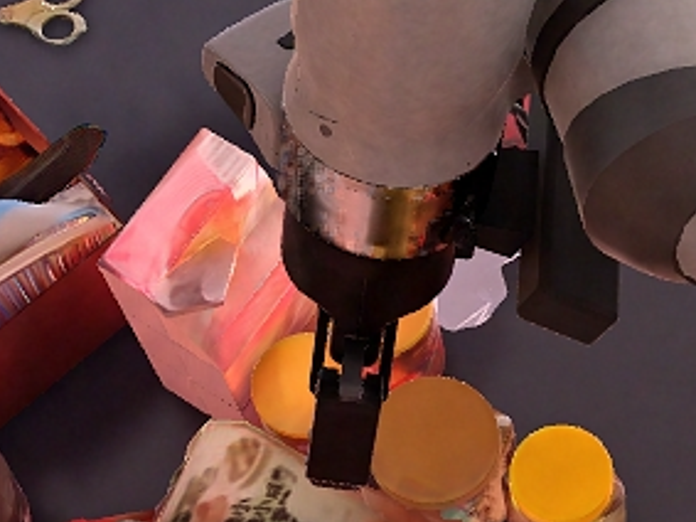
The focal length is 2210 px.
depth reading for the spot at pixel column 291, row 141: 85.5 cm
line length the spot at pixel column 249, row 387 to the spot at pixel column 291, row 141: 51.0 cm
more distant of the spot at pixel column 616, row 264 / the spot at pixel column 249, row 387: The spot at pixel column 249, row 387
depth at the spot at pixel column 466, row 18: 77.1 cm
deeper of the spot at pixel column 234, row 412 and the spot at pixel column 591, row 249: The spot at pixel column 234, row 412
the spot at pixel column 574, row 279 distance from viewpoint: 87.3 cm
